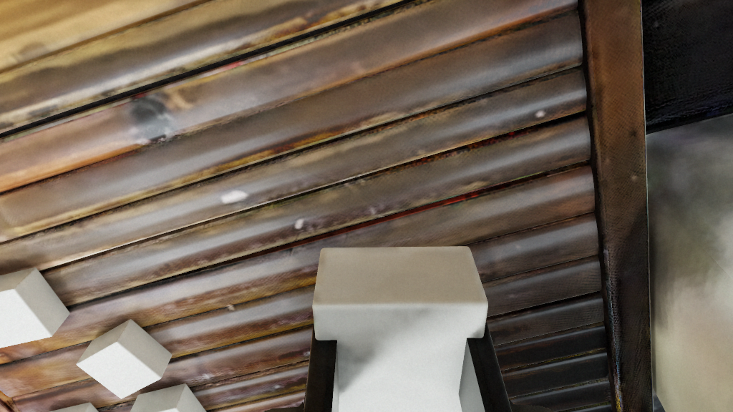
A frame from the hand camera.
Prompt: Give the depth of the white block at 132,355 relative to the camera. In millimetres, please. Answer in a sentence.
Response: From where the picture was taken, the white block at 132,355 is about 355 mm away.

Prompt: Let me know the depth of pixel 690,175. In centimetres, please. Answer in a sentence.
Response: The distance between the lens and pixel 690,175 is 38.9 cm.

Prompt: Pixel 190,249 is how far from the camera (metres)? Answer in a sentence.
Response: Pixel 190,249 appears at a camera distance of 0.340 m.

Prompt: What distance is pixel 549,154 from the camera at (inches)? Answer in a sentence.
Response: Pixel 549,154 sits 12.1 in from the camera.

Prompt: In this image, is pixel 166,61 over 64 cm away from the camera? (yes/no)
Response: No.

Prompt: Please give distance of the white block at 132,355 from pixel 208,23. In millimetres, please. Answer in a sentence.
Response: Pixel 208,23 lies at a distance from the white block at 132,355 of about 252 mm.

